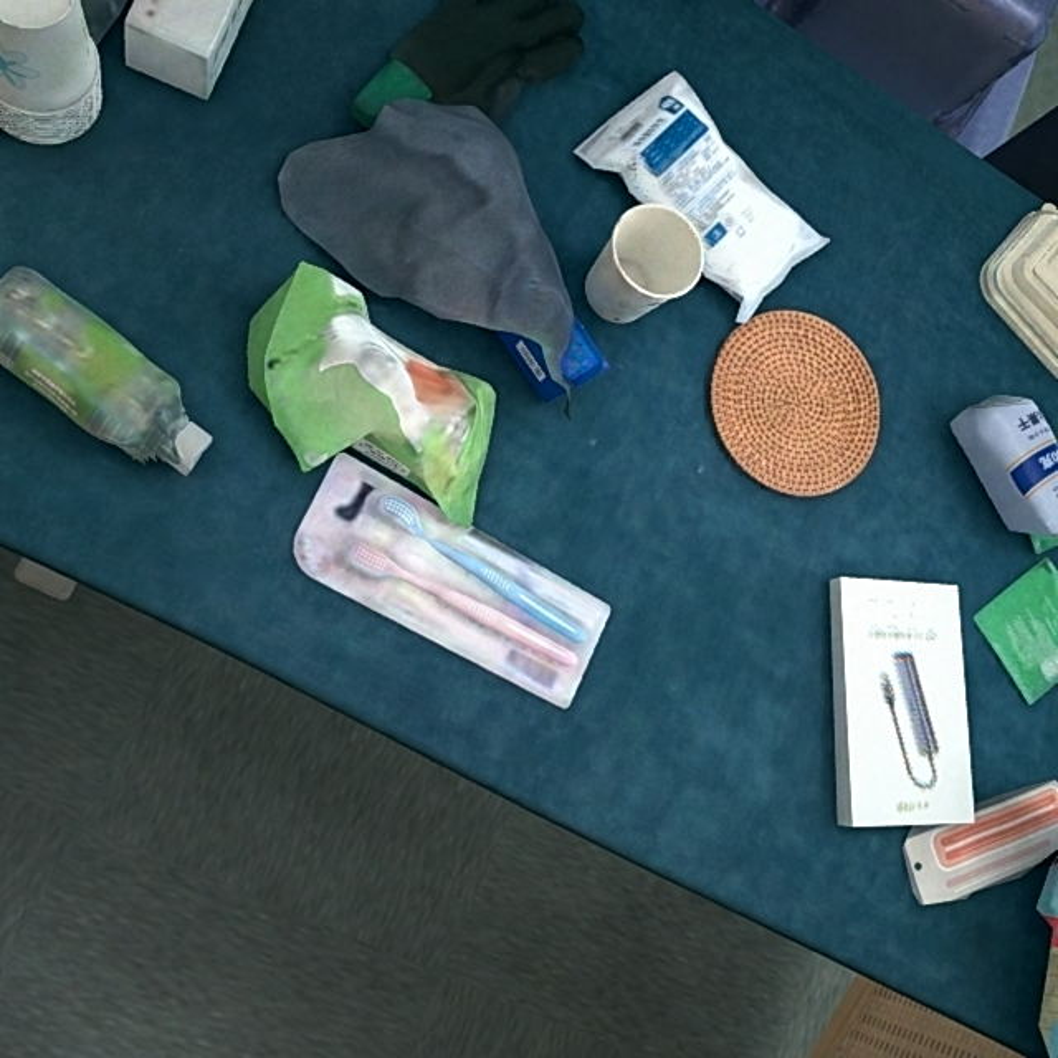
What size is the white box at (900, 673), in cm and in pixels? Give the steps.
Real size ≈ 19.1 cm
Edge pixels: (897, 582), (905, 824)
Size in pixels = √((905 - 897)² + (824 - 582)²) = 242 px
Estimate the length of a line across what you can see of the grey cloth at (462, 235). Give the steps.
Real size ≈ 12.8 cm
Edge pixels: (417, 305), (515, 154)
Size in pixels = √((515 - 417)² + (305 - 154)²) = 180 px
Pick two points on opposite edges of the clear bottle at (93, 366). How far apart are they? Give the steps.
Real size ≈ 6.3 cm
Edge pixels: (61, 408), (119, 334)
Size in pixels = √((119 - 61)² + (408 - 334)²) = 94 px
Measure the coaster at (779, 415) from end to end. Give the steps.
Real size ≈ 15.7 cm
Edge pixels: (794, 310), (794, 495)
Size in pixels = 495 - 310 = 185 px
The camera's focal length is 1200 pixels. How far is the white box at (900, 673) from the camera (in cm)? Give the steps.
Distance = focal length × real size / size in pixels = 1200 × 19.1 / 242 = 94.7 cm
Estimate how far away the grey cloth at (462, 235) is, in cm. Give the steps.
Distance = focal length × real size / size in pixels = 1200 × 12.8 / 180 = 85.3 cm
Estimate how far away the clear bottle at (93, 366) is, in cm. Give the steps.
Distance = focal length × real size / size in pixels = 1200 × 6.3 / 94 = 80.4 cm
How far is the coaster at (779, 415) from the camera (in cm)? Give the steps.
Distance = focal length × real size / size in pixels = 1200 × 15.7 / 185 = 101.8 cm
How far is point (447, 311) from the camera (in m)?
0.871
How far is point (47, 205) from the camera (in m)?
0.833
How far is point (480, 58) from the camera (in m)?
0.928
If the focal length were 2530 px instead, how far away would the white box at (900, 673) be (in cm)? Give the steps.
Distance = focal length × real size / size in pixels = 2530 × 19.1 / 242 = 199.7 cm
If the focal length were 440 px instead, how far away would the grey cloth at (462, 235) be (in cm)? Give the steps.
Distance = focal length × real size / size in pixels = 440 × 12.8 / 180 = 31.3 cm
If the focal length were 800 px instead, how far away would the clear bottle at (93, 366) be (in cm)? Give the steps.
Distance = focal length × real size / size in pixels = 800 × 6.3 / 94 = 53.6 cm
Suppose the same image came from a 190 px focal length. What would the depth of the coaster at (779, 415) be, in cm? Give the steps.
Distance = focal length × real size / size in pixels = 190 × 15.7 / 185 = 16.1 cm
